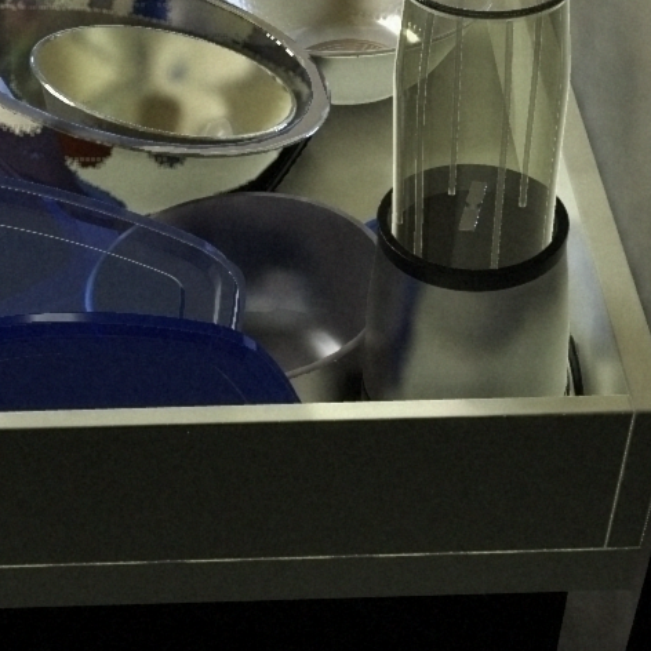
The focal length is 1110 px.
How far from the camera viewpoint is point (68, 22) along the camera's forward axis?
895 millimetres

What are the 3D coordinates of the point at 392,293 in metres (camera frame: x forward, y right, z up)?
(0.559, 0.034, 0.016)

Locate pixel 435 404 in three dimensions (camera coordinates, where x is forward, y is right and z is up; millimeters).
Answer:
(546, 54, -39)

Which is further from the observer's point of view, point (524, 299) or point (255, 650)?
point (255, 650)

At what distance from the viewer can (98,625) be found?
801mm

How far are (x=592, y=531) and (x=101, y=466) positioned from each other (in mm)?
265

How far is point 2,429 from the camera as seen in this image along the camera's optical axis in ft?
1.79

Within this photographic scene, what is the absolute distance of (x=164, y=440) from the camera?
0.55 meters

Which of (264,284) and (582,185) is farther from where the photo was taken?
(264,284)

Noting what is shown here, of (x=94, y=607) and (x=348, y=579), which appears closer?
(x=348, y=579)

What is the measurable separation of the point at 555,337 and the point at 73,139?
335 millimetres

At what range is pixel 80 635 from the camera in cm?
80.9

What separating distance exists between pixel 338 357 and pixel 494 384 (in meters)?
0.09

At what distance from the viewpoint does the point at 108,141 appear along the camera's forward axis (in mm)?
692

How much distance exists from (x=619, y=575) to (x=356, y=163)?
1.392 feet

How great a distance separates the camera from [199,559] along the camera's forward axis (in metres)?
0.61

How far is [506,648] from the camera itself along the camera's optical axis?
0.82m

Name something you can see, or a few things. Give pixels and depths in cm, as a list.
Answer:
- blender cup [472,18]: 45.3 cm
